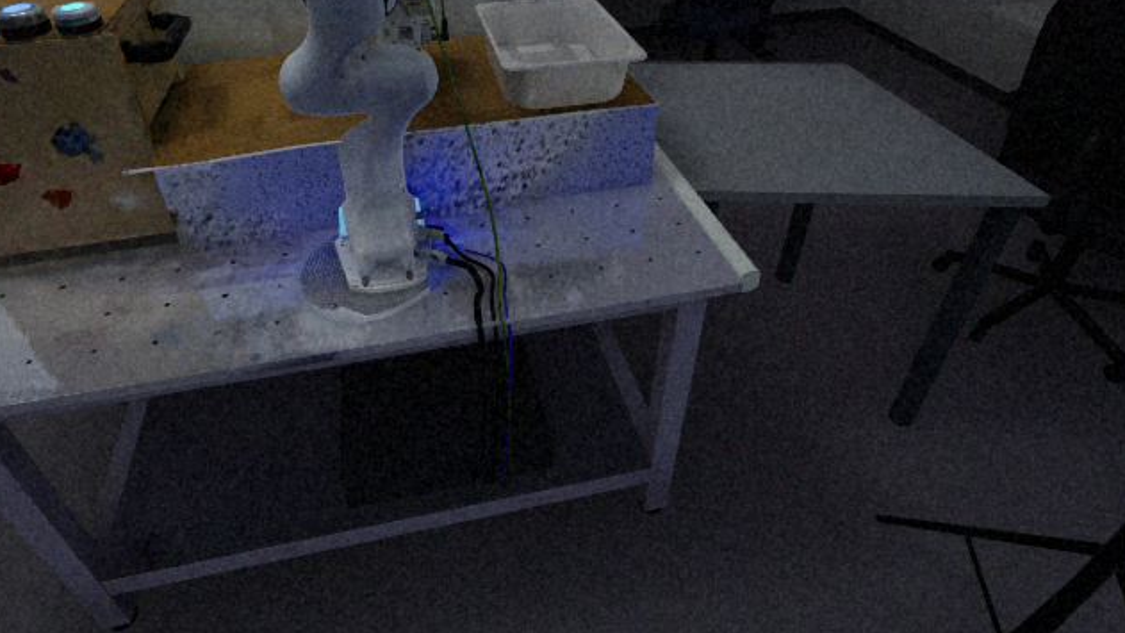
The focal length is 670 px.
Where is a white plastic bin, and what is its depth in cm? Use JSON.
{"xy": [541, 34], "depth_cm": 165.8}
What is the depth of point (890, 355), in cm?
214.3
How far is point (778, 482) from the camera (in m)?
1.791
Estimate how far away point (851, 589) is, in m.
1.566
